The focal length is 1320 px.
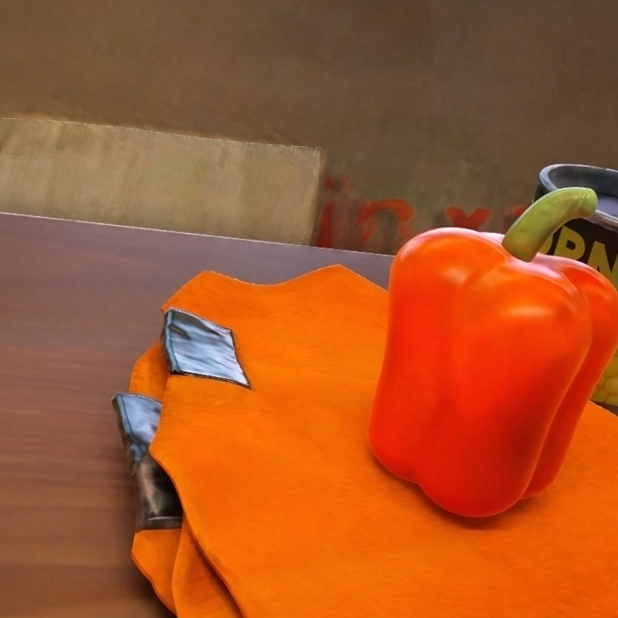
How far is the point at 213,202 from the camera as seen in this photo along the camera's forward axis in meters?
0.472

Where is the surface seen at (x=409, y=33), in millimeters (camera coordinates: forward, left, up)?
(479, -36, 100)

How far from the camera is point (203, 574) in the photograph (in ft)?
0.808

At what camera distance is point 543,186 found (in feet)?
1.297

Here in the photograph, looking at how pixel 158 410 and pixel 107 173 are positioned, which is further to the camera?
pixel 107 173

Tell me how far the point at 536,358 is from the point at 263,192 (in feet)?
0.769

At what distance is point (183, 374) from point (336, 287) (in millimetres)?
91

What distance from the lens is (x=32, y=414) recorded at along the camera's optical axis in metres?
0.316

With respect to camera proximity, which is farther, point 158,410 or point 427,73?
point 427,73

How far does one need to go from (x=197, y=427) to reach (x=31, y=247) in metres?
0.154

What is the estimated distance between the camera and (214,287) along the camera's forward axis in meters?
0.354

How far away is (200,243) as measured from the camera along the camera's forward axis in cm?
44.2

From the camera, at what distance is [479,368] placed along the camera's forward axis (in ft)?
0.854

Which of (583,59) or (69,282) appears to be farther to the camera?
(583,59)

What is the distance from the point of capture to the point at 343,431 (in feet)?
0.984

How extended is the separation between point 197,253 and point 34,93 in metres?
0.078

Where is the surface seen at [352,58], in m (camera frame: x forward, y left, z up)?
(0.475, -0.016, 0.090)
